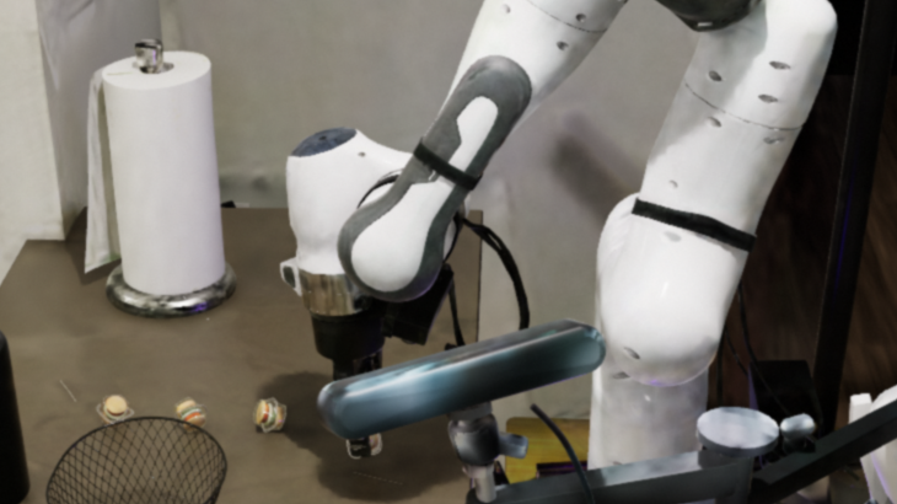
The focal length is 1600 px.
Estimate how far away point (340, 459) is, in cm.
177.2
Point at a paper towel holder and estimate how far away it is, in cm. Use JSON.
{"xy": [209, 301], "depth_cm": 207.6}
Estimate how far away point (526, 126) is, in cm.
282.1
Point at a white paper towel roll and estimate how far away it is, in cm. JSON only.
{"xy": [150, 143], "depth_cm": 195.9}
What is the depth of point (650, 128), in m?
2.790
